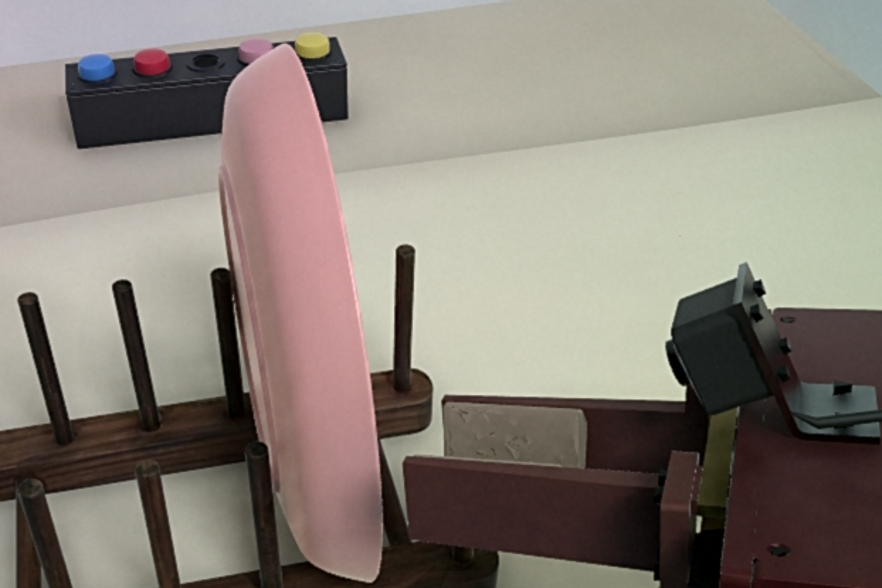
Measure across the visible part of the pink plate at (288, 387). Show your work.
Actual size ≈ 16.9 cm
Opposite edges: (256, 59), (342, 576)
Apparent size = √((342 − 256)² + (576 − 59)²) = 524 px
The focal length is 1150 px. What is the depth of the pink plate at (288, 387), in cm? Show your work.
Depth = focal length × actual size / apparent size = 1150 × 16.9 / 524 = 37.1 cm
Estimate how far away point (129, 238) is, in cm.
63.9
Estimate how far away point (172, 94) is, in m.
0.695
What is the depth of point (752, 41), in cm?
80.3
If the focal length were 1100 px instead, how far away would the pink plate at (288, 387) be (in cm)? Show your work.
Depth = focal length × actual size / apparent size = 1100 × 16.9 / 524 = 35.5 cm
